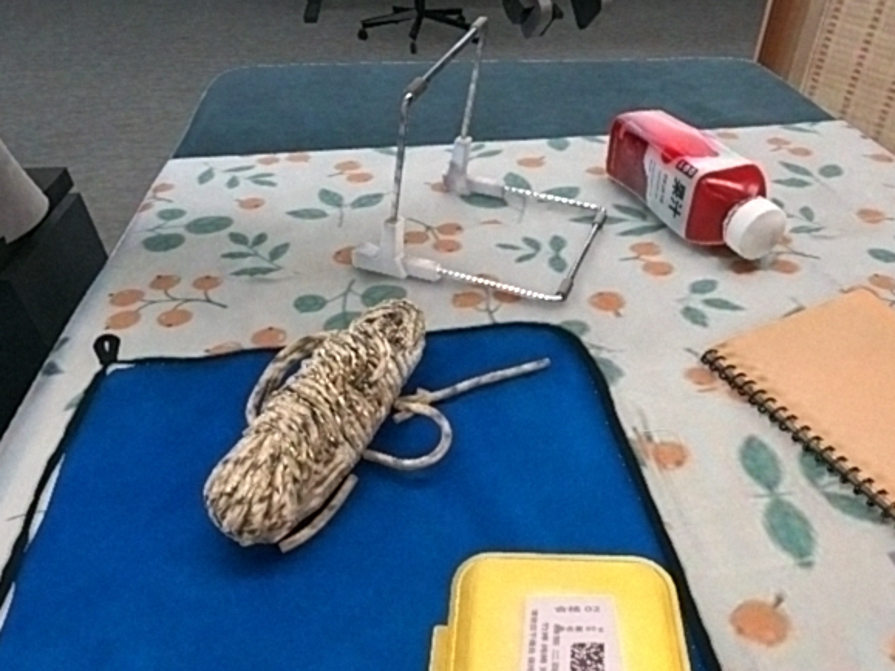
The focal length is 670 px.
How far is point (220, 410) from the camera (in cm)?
37.4
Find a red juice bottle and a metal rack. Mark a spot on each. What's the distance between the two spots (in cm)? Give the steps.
Red juice bottle: at (659, 152), depth ≈ 52.8 cm
Metal rack: at (362, 255), depth ≈ 48.2 cm
Offset in the image plane ≈ 24.2 cm
Depth offset = 52.8 − 48.2 = 4.6 cm
Distance = √(offset in the image plane² + depth offset²) = √(24.2² + 4.6²) = 24.6 cm
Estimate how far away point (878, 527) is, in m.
0.33
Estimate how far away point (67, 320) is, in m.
0.55
